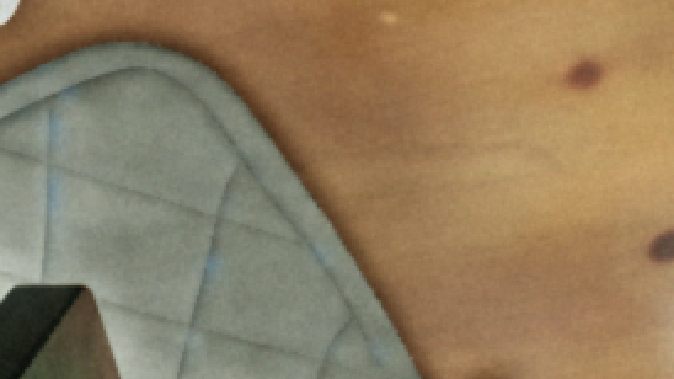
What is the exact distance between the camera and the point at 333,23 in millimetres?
216

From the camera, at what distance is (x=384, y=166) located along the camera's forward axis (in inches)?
9.29

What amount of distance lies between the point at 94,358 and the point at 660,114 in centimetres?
20.2

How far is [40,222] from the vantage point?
0.825ft

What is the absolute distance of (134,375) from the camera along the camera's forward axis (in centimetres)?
28.1

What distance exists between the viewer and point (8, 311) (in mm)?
68

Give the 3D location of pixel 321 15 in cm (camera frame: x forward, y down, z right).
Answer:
(21.5, -5.1, -0.3)

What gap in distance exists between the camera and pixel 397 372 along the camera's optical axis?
270 millimetres

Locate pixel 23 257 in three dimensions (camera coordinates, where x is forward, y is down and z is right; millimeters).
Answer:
(258, 26, -111)

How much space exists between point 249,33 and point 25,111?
0.076 metres

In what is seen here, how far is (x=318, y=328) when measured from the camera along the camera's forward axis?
26.4cm

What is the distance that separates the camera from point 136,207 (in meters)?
0.245

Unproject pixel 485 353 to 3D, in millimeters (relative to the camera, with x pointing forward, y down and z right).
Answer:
(270, 68, 62)

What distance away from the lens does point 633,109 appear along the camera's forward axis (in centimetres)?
21.9
